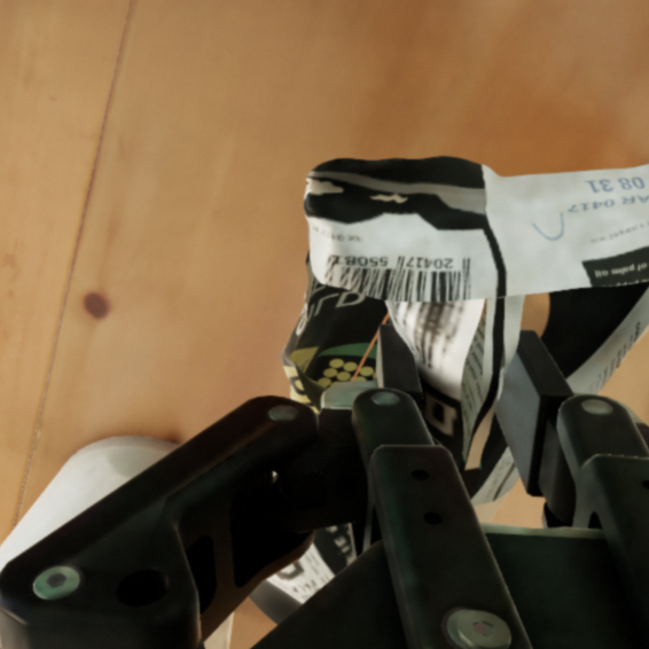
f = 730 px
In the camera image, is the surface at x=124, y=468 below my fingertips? yes
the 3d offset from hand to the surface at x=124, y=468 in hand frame 0.178 meters left, 0.218 meters down, 0.274 meters forward
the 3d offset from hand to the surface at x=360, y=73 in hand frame 0.017 meters left, 0.047 meters up, 0.281 meters forward
